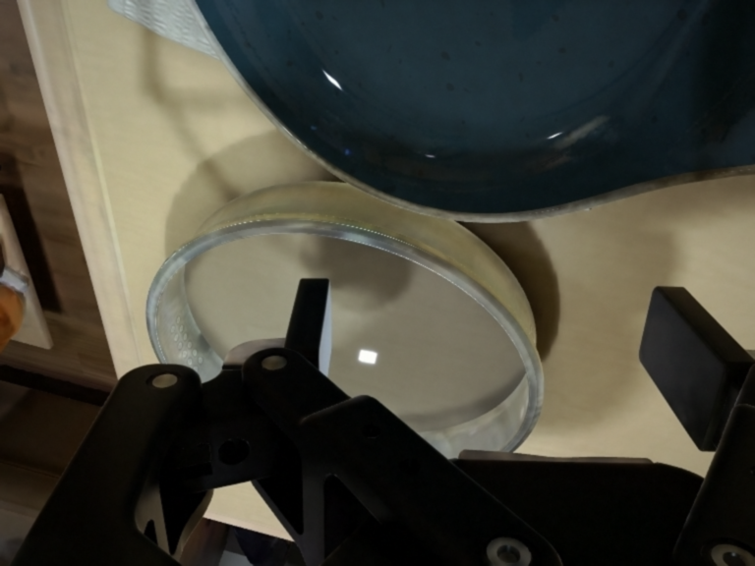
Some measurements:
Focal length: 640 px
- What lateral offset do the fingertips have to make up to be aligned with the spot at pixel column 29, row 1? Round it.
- Left: 17 centimeters.
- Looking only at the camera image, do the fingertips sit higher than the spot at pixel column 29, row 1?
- No.
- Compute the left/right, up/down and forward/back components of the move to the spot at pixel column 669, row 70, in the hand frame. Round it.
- Right: 5 centimeters, up: 5 centimeters, forward: 4 centimeters.
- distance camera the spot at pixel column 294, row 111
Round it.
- 23 centimeters.
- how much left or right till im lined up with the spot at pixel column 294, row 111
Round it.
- Left: 6 centimeters.
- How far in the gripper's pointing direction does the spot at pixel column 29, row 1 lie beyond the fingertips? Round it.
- 13 centimeters.
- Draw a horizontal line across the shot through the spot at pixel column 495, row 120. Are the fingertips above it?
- No.
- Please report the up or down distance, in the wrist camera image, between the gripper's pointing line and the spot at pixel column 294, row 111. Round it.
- Up: 4 centimeters.
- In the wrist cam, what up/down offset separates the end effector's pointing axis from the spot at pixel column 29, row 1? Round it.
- Up: 7 centimeters.
